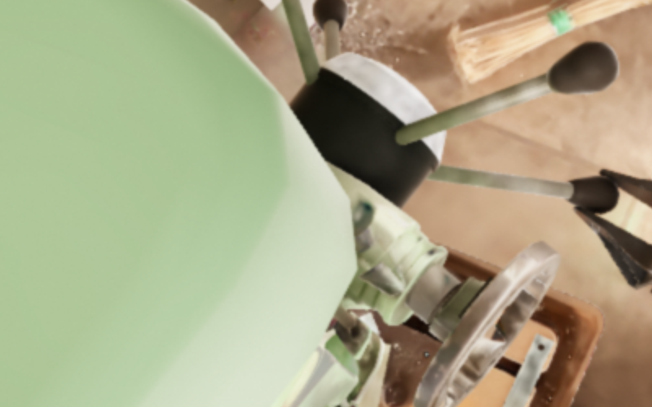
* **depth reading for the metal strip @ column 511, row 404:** 130.7 cm
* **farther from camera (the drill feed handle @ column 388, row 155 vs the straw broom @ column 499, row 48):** the straw broom
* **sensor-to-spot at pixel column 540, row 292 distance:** 87.9 cm
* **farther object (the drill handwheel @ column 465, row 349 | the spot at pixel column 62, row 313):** the drill handwheel @ column 465, row 349
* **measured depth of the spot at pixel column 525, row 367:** 131.3 cm
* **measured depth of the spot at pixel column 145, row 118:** 47.1 cm
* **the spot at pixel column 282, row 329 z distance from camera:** 55.6 cm
